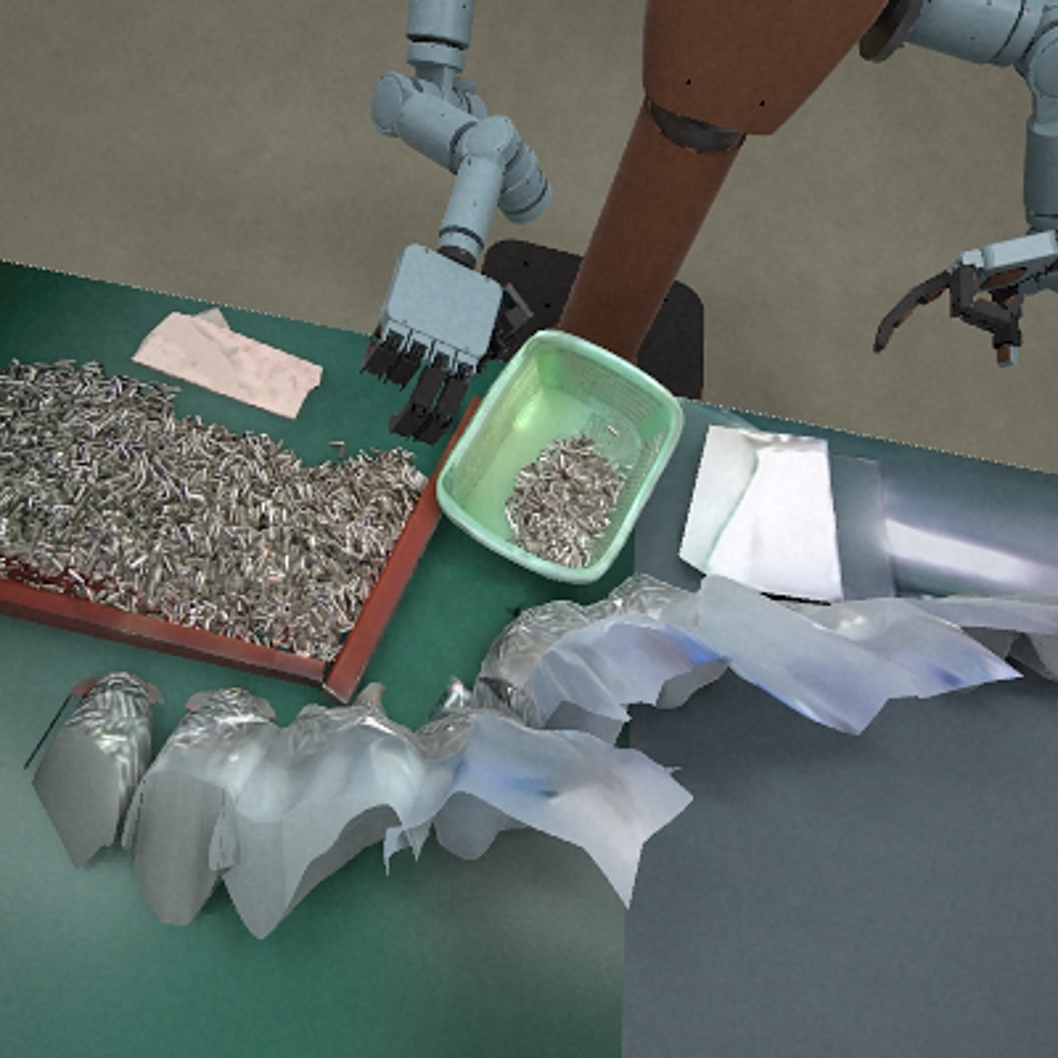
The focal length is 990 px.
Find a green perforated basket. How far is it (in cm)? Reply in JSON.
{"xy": [556, 390], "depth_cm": 126.8}
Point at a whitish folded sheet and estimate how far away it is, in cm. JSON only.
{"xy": [215, 361], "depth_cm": 116.8}
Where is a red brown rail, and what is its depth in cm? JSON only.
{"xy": [48, 607], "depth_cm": 95.4}
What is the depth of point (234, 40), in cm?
246.6
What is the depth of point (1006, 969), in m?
1.06
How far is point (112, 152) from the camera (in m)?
2.21
